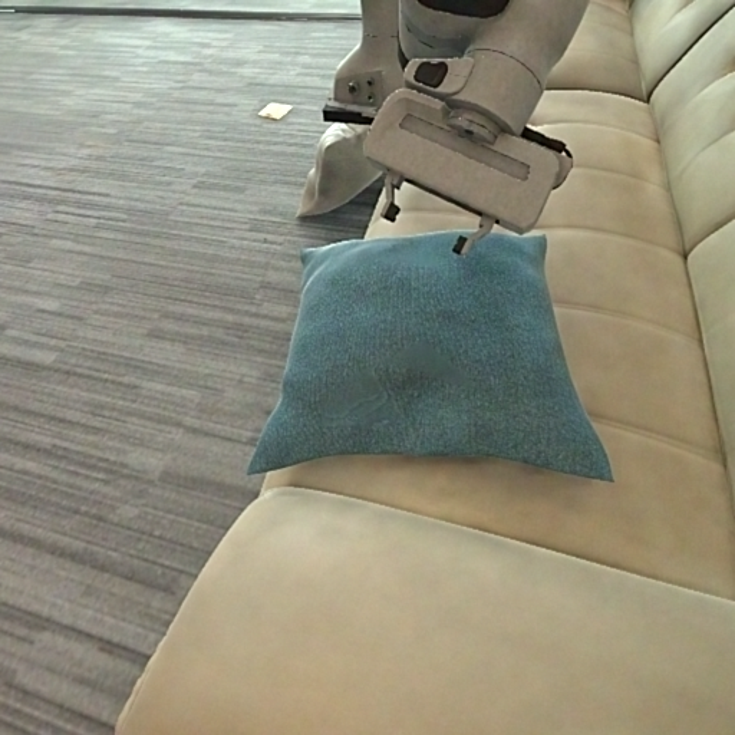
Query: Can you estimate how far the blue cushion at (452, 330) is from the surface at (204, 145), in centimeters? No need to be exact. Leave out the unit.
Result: 178
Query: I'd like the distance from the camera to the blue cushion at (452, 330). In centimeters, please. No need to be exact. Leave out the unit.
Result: 48
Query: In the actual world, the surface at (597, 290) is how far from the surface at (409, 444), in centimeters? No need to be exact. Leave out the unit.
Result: 45
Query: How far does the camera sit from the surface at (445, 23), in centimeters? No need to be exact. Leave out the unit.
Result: 38
